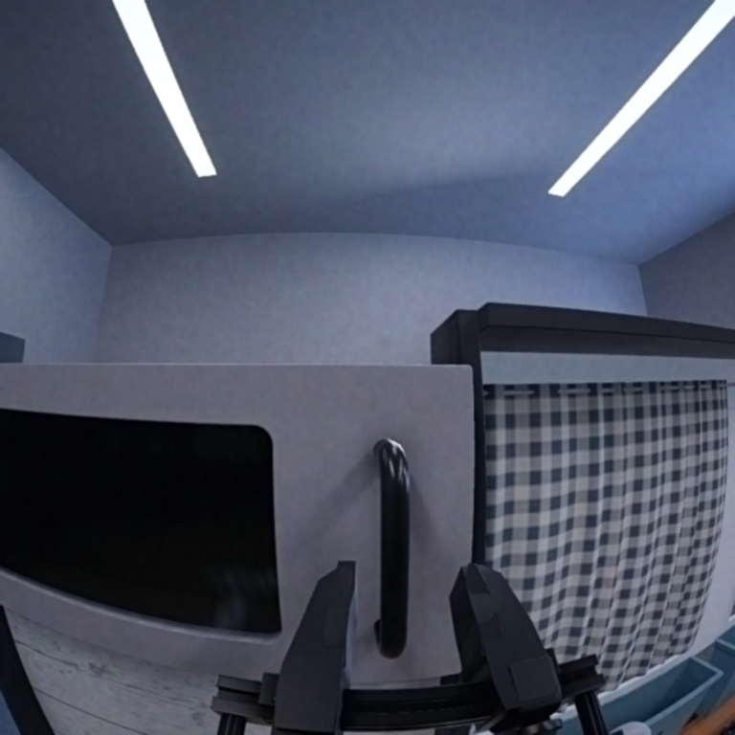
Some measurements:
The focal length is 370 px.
Which would the camera see as farther away: the surface at (x=535, y=571) or the surface at (x=697, y=387)? the surface at (x=697, y=387)
the surface at (x=278, y=586) further than 300 mm from cam
Answer yes or no. no
How far is the surface at (x=597, y=583) from where the picture was taken? (in millimetres) around 201 mm
I want the depth gap: how far behind the surface at (x=575, y=329) is the surface at (x=669, y=411)? (in millimetres) around 53 mm
How far back from the lens is the surface at (x=317, y=517)? (in millimetres) around 138 mm
how far is the surface at (x=597, y=583) from the surface at (x=575, y=329) in real life
(in millimetres) around 189 mm
Determine the distance from the surface at (x=535, y=571) to the surface at (x=697, y=387). (in millimetres) around 206 mm
